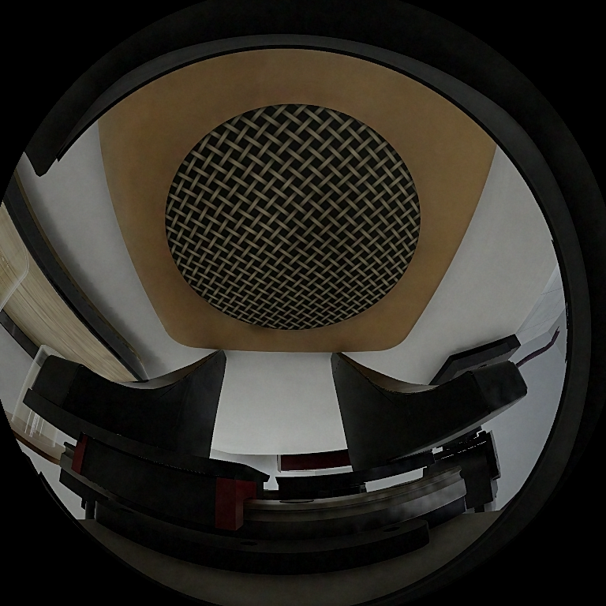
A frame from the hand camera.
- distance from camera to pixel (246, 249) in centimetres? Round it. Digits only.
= 8
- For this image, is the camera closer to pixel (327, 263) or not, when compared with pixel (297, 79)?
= no
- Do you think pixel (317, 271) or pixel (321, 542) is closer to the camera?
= pixel (321, 542)
